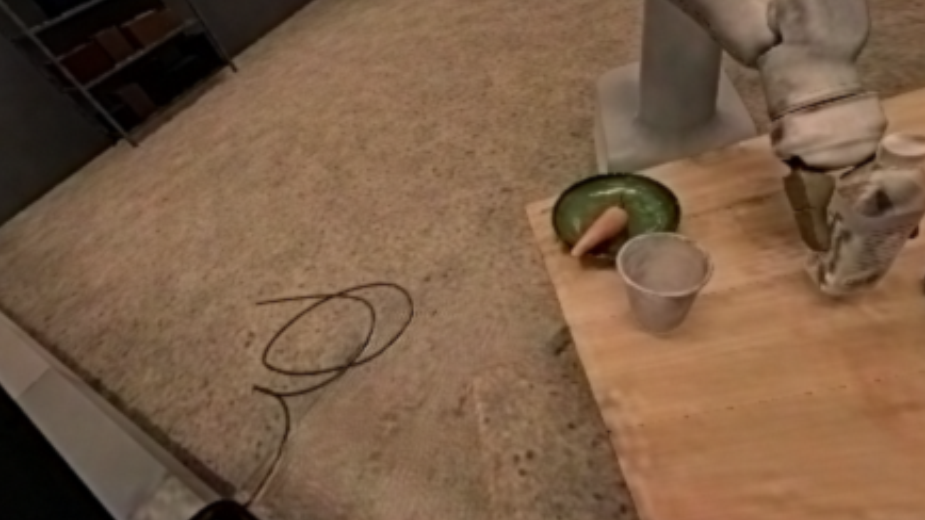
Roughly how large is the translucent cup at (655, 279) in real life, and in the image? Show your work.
True span ~ 12.6 cm
Edge pixels: (633, 317), (682, 235)
Span in the image = sqrt((682 - 633)**2 + (317 - 235)**2) = 96 px
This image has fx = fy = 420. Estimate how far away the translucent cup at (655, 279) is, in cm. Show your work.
Depth = focal length * true span / span in the image = 420 * 12.6 / 96 = 55.1 cm
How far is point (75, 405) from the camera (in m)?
0.89
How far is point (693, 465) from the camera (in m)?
0.47
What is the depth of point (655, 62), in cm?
96.0
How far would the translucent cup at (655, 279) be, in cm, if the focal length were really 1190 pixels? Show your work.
Depth = focal length * true span / span in the image = 1190 * 12.6 / 96 = 156.2 cm
